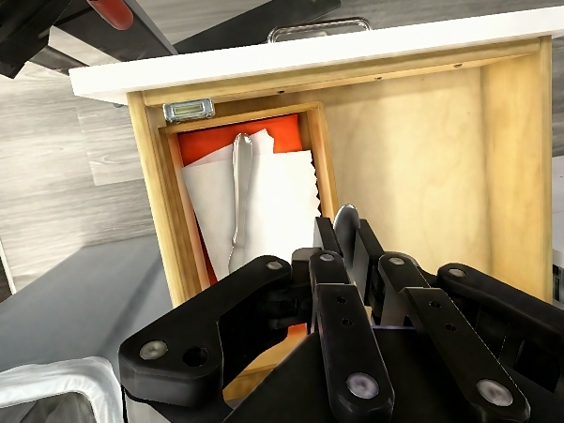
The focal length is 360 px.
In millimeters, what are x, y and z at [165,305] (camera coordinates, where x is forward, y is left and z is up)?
(839, 267, -211)

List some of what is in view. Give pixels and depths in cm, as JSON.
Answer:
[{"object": "red napkin", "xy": [211, 139], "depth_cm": 36.6}, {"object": "butter knife", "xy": [243, 148], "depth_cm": 36.1}]

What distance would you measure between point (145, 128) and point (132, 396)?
0.822 feet

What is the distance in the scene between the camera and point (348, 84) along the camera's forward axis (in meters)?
0.380

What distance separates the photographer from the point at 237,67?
0.881 ft

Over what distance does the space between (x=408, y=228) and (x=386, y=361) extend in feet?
1.201

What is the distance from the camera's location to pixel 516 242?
1.315 ft

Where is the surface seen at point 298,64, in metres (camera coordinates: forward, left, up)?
(0.273, -0.013, 0.116)

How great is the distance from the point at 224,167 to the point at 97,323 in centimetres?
39.2

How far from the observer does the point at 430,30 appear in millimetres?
280

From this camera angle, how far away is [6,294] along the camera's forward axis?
109.4 centimetres

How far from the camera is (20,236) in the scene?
41.75 inches

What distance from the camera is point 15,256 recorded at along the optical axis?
1.072 meters

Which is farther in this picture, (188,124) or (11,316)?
(11,316)

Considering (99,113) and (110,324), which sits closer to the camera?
(110,324)

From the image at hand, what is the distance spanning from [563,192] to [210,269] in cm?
77.8

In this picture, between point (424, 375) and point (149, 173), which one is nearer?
point (424, 375)

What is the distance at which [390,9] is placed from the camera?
3.403ft
